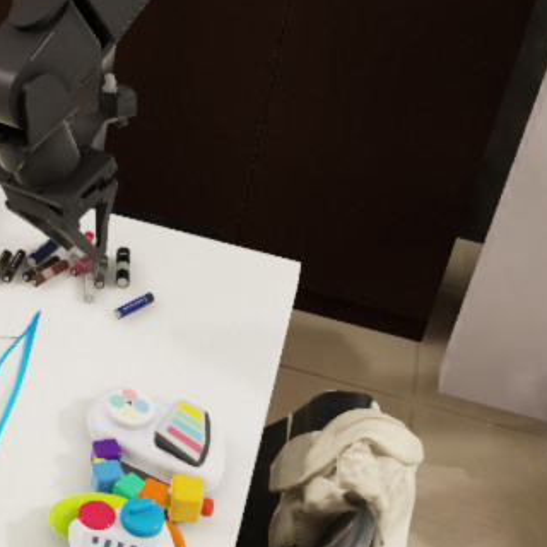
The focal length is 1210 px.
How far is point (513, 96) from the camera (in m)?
2.55
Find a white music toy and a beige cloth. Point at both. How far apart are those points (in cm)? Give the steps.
White music toy: pixel (135, 441), depth ≈ 95.1 cm
Beige cloth: pixel (364, 460), depth ≈ 95.2 cm
Difference in the image plane ≈ 18.1 cm
Depth difference = 95.2 − 95.1 = 0.1 cm
Total distance = √(difference in the image plane² + depth difference²) = √(18.1² + 0.1²) = 18.1 cm
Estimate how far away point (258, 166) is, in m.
2.30
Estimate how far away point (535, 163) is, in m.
2.01
